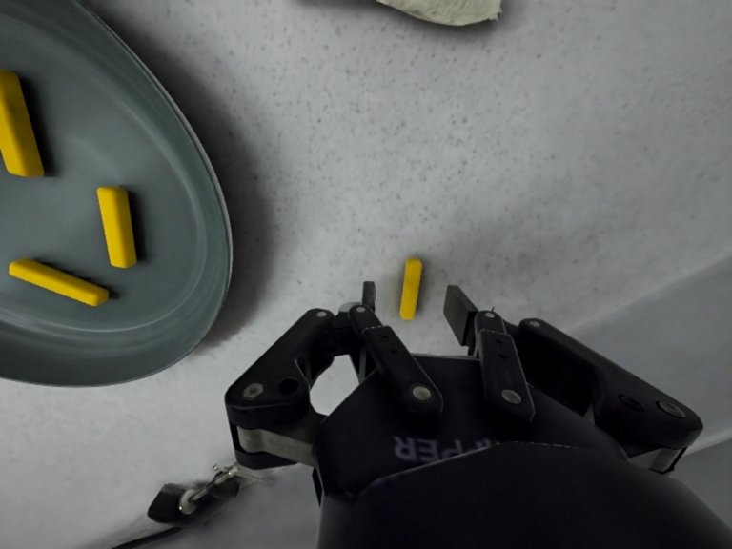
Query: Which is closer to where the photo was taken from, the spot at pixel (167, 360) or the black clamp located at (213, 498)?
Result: the spot at pixel (167, 360)
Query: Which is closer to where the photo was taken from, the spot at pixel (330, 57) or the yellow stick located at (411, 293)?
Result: the spot at pixel (330, 57)
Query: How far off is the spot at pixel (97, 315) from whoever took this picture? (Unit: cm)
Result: 20.2 cm
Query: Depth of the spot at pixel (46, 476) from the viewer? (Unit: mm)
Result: 286 mm
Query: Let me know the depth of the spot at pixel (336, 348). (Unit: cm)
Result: 12.0 cm
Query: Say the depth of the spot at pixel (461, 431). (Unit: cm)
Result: 6.8 cm
